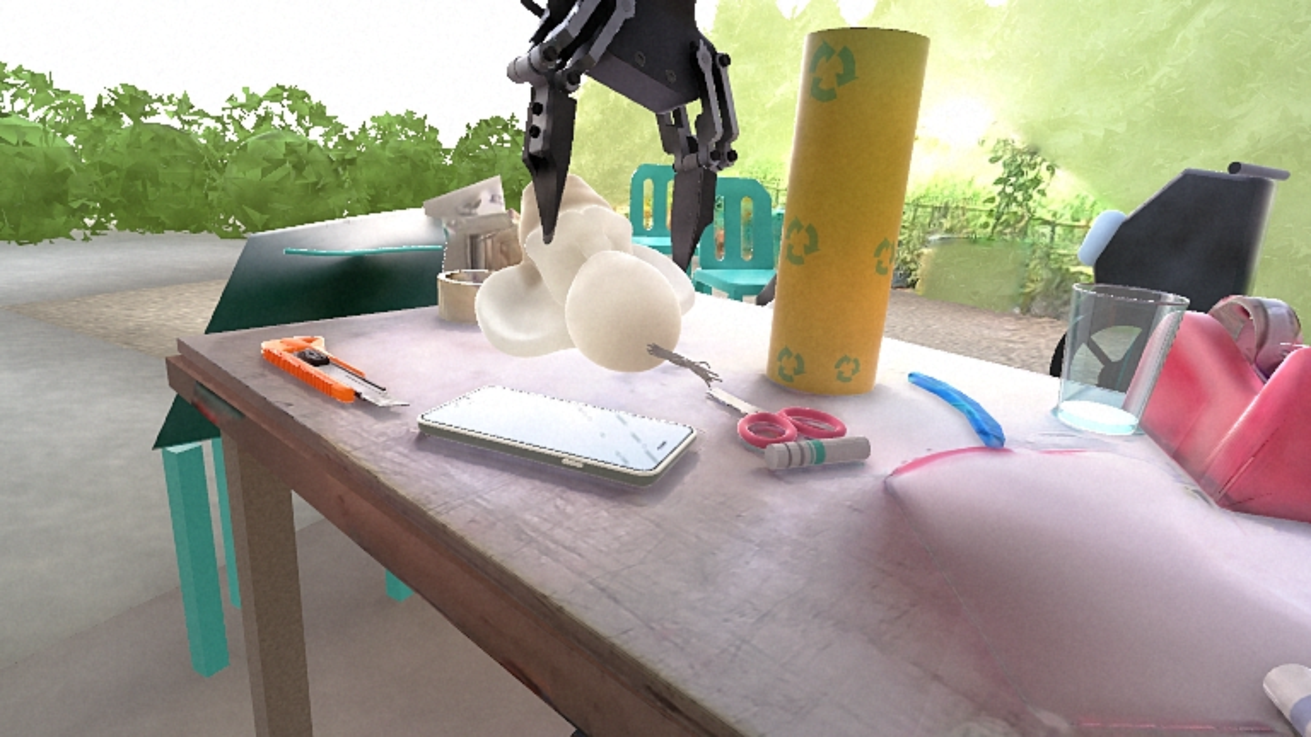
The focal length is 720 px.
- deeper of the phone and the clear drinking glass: the clear drinking glass
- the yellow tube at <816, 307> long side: 27 cm
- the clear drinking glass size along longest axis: 12 cm
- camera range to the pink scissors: 49 cm
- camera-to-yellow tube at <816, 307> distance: 55 cm
